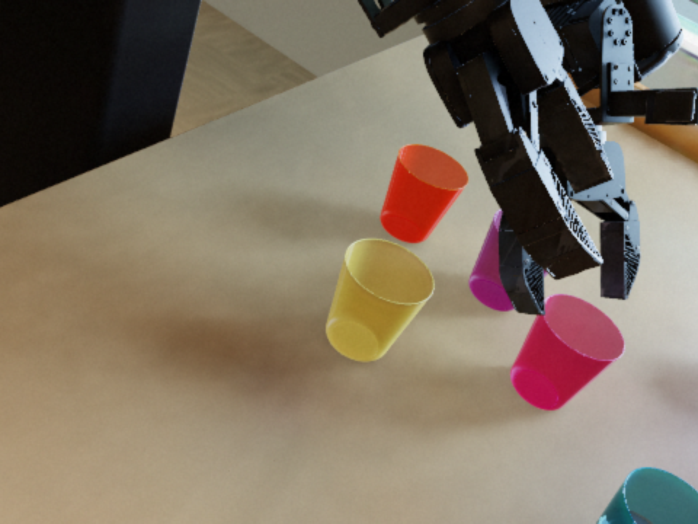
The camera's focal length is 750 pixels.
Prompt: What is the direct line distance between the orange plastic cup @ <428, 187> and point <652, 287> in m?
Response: 0.352m

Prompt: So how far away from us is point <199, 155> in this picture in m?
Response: 0.787m

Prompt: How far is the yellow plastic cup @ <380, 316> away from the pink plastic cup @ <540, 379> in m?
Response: 0.161m

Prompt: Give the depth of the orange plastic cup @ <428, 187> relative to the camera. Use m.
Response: 0.733m

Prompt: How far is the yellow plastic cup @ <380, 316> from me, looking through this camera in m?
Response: 0.585m

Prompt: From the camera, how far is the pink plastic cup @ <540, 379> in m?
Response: 0.641m

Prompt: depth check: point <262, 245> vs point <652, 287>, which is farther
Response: point <652, 287>

